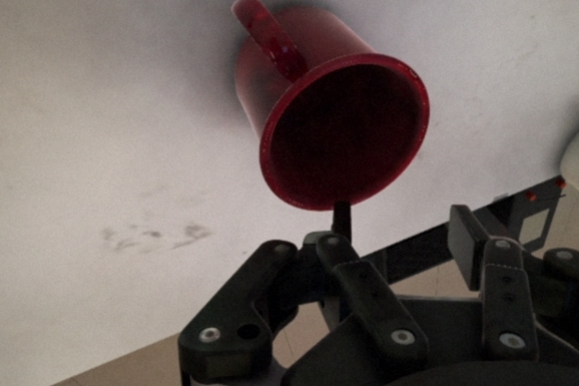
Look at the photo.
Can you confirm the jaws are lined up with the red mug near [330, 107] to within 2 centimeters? no
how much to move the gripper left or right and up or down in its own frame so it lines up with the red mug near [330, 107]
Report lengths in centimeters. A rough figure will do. left: 4 centimeters, then up: 3 centimeters
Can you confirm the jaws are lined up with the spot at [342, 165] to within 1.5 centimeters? no
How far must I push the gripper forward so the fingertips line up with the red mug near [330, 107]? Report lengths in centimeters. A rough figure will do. 13 centimeters
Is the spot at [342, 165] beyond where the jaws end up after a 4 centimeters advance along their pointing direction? yes
